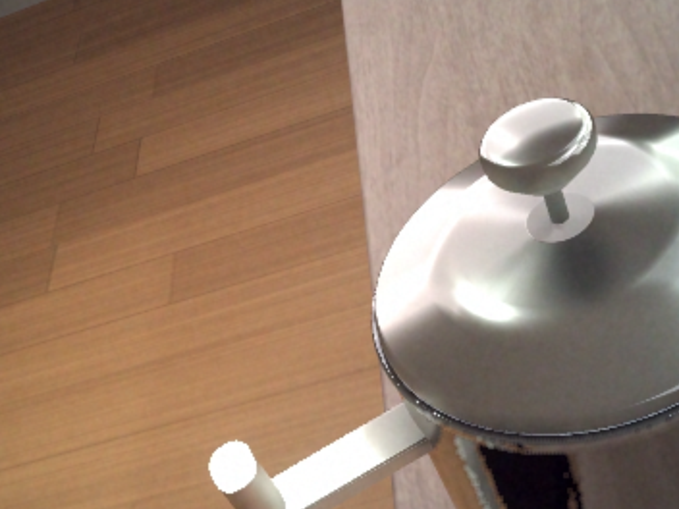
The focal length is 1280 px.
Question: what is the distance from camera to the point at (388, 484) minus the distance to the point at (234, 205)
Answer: -1.8 feet

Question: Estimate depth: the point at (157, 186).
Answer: 7.2 feet

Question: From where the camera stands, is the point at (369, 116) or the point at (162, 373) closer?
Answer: The point at (369, 116)

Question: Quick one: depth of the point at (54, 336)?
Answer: 6.5 feet

